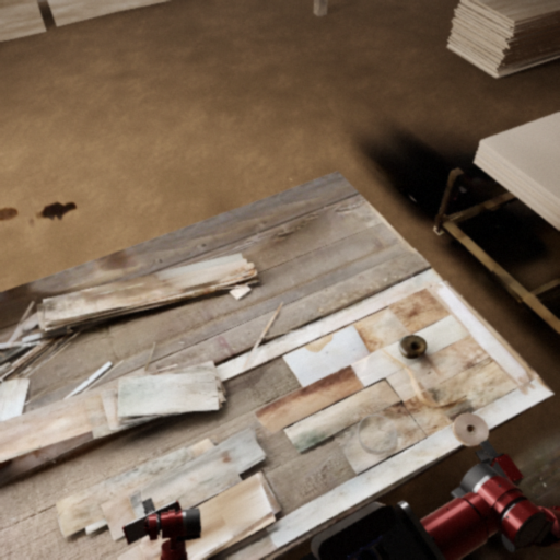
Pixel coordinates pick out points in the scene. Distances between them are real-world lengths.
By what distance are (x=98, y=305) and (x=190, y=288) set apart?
0.36m

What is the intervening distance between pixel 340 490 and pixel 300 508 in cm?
13.9

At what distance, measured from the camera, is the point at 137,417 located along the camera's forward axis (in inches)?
74.27

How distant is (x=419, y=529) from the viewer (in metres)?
1.17

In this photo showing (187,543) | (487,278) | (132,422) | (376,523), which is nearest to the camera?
(376,523)

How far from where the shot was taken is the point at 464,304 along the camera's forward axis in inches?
88.64

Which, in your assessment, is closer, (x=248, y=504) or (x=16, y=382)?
(x=248, y=504)

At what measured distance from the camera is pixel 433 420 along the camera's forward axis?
1.94 meters

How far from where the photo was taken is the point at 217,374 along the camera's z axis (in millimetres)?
2032

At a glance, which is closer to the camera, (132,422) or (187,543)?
(187,543)

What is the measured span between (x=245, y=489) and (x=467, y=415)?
31.12 inches

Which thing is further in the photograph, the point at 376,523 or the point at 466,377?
the point at 466,377

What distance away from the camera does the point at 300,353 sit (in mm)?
2101

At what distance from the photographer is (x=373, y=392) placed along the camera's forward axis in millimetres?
2004

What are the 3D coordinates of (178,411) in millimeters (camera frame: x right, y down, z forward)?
(-343, 447, 1911)

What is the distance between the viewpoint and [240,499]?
5.729 feet

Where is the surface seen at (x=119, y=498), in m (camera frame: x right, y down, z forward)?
(-0.494, 0.673, 1.738)

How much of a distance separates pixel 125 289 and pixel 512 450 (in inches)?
75.76

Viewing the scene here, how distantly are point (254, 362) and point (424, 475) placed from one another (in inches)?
42.74

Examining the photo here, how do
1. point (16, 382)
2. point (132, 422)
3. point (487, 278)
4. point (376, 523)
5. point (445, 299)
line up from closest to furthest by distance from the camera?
point (376, 523), point (132, 422), point (16, 382), point (445, 299), point (487, 278)

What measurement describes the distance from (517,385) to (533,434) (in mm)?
861

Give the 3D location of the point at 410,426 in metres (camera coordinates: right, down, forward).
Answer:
(0.446, 0.498, 1.923)

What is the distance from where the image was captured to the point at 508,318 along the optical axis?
3.18 metres
